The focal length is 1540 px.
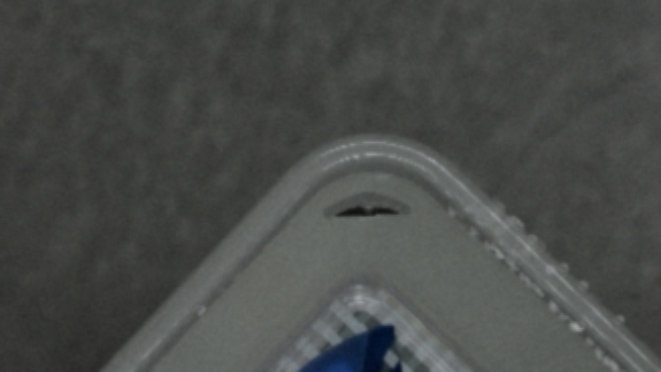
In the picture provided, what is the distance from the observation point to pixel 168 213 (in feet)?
0.740

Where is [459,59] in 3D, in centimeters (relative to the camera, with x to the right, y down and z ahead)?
(1.9, -1.9, 22.6)

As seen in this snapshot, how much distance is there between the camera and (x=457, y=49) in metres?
0.226

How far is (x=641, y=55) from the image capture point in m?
0.226

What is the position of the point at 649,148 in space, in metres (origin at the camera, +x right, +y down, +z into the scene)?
(0.046, -0.005, 0.225)

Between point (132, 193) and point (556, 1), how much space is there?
6.8cm

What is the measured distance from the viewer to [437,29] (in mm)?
226

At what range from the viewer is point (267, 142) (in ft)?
0.742

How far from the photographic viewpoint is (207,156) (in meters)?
0.226

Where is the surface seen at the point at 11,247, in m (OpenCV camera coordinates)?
(-0.046, 0.009, 0.223)

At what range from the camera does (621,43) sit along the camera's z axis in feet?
0.742

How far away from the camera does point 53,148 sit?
0.741ft

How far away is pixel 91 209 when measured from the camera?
0.225 m
